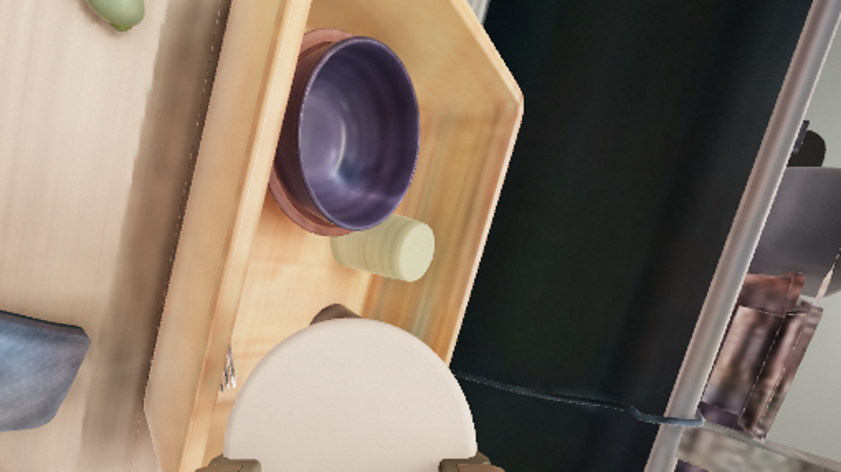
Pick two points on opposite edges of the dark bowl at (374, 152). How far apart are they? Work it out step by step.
Physical size ≈ 13.8 cm
Edge pixels: (330, 223), (374, 38)
Size in the image = √((374 − 330)² + (223 − 38)²) = 190 px
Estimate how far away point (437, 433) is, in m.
0.080
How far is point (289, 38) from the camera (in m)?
0.170
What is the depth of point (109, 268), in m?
0.253
